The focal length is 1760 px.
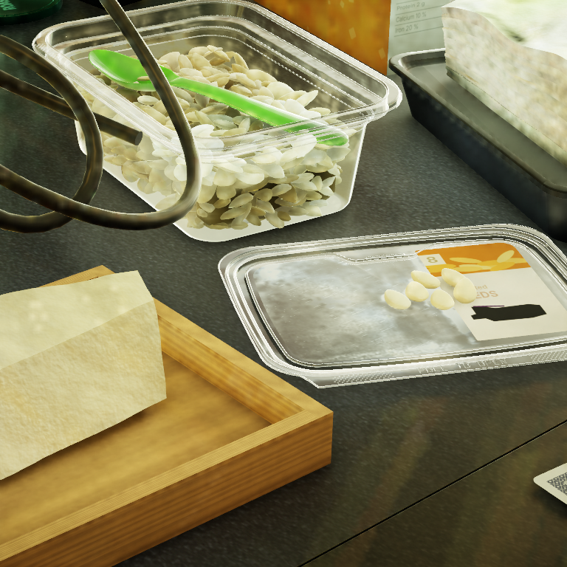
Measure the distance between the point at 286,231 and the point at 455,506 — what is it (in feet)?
0.813

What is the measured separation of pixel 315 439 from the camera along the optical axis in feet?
2.320

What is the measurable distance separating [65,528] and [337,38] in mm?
570

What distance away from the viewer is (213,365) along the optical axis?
75.1 cm

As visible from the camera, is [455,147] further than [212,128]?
Yes

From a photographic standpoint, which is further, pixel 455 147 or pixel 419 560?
pixel 455 147

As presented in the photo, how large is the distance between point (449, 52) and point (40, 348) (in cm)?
39.7

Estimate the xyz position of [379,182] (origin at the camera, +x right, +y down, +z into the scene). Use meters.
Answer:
(0.052, -0.055, 0.960)

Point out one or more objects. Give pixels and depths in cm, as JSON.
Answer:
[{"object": "wooden tray", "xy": [277, 400], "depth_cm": 72.2}, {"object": "green spoon", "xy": [252, 108], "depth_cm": 91.5}]

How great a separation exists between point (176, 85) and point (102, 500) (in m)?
0.340

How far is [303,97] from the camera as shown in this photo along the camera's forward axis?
94.5 centimetres

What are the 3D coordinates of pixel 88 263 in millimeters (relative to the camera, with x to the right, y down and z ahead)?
(-97, -10, 868)

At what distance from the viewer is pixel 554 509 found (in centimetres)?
69.6

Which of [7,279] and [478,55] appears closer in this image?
[7,279]

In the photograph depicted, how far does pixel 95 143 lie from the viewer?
20.16 inches

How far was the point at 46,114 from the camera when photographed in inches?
40.60

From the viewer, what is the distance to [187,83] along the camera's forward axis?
36.76 inches

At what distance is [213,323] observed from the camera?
818mm
